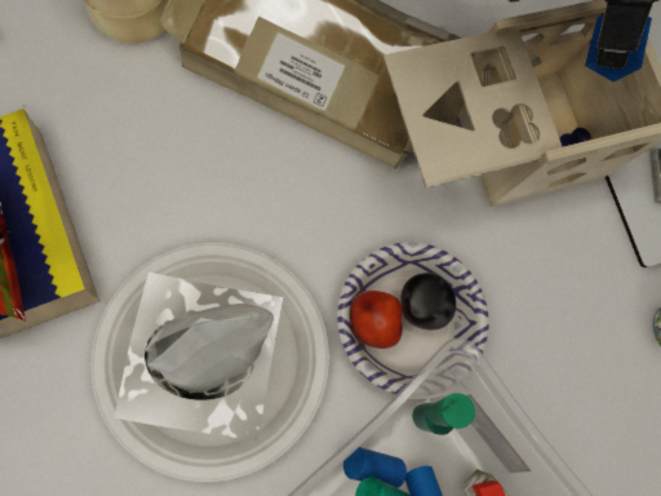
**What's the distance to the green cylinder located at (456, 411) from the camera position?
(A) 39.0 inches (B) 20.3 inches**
(B)

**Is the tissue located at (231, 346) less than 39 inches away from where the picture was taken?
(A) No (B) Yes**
(B)

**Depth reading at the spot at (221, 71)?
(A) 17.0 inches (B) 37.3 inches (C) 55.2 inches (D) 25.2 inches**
(D)

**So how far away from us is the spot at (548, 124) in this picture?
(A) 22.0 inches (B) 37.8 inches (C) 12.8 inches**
(A)

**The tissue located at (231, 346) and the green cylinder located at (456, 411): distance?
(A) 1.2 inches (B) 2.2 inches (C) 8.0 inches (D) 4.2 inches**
(C)

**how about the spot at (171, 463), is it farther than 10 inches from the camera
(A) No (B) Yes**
(B)

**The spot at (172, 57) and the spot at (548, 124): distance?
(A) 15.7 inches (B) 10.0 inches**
(A)

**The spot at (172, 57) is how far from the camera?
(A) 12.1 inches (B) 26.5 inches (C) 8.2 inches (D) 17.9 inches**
(B)

